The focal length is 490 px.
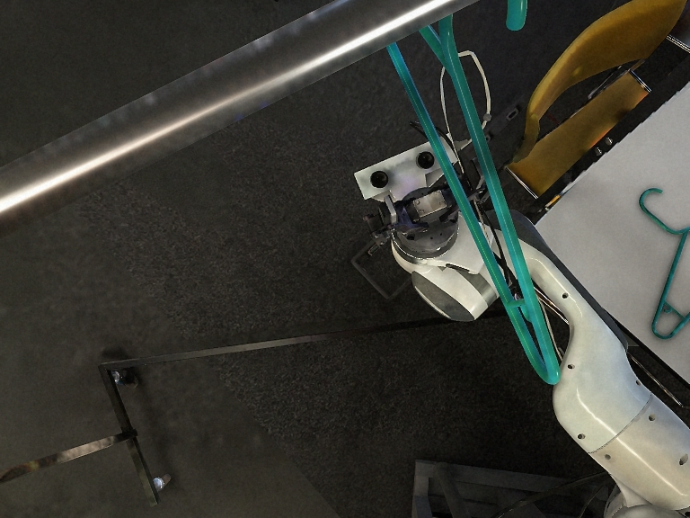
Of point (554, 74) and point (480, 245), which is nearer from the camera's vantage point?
point (480, 245)

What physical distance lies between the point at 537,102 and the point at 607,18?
23.9 cm

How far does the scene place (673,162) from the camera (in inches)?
40.76

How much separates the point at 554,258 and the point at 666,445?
0.252 metres

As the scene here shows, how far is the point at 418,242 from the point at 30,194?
0.435 metres

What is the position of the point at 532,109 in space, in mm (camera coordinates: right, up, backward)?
(424, 338, -1101)

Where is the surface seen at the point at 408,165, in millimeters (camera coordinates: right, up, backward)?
(82, 121, -628)

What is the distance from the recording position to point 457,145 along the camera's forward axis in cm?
63.1

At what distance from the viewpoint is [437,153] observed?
1.342 ft

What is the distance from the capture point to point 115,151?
19.8cm

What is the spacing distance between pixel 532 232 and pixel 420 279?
16.6 cm

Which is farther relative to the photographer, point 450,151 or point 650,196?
point 650,196

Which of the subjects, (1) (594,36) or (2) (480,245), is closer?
(2) (480,245)

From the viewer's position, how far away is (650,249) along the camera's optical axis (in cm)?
101.0

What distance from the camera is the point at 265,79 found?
19.8 cm

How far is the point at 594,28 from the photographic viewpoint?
3.626 feet

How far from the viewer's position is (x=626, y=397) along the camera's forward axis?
1.893ft
